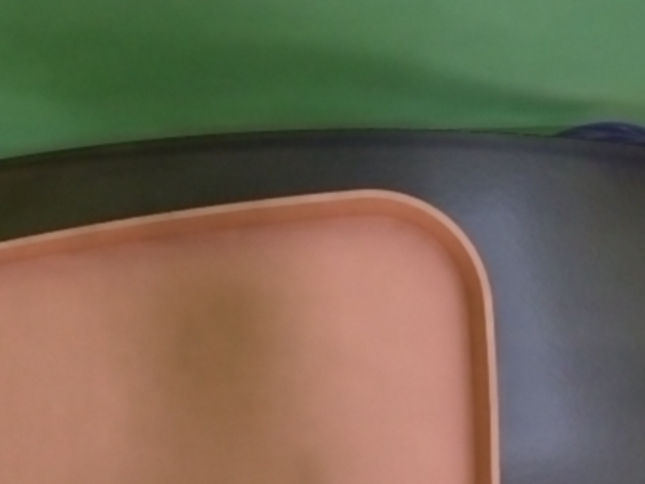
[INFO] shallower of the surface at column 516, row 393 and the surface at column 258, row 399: the surface at column 258, row 399
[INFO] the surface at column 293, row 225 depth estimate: 16.2cm
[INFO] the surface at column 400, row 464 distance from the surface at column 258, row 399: 4.4cm
